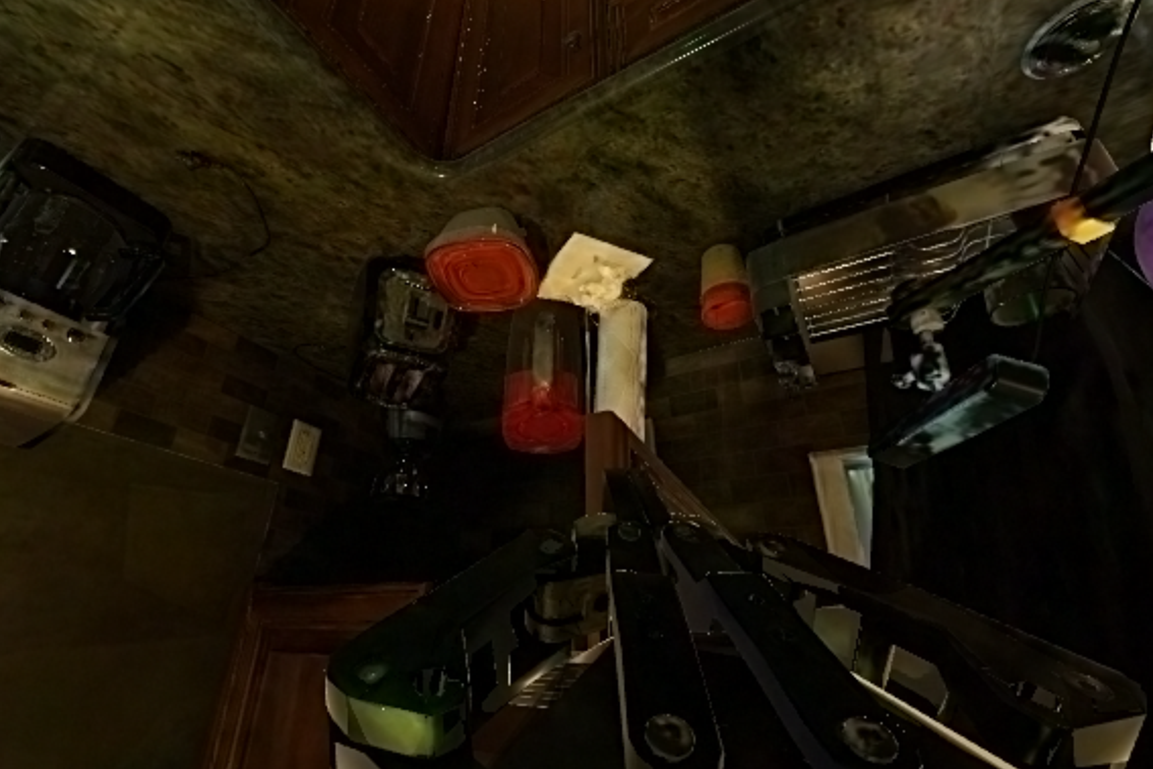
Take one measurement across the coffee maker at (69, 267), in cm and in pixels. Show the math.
Actual size ≈ 15.6 cm
Edges: (51, 311), (93, 211)
Apparent size = √((93 − 51)² + (311 − 211)²) = 108 px
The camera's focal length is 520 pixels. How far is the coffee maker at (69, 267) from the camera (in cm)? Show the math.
Distance from the camera = focal length × actual size ÷ apparent size = 520 × 15.6 ÷ 108 = 75.1 cm
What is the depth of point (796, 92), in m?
0.605
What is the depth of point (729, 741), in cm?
7.2
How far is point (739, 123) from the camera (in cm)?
64.2
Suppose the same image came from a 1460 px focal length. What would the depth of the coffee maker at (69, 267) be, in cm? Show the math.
Distance from the camera = focal length × actual size ÷ apparent size = 1460 × 15.6 ÷ 108 = 210.9 cm
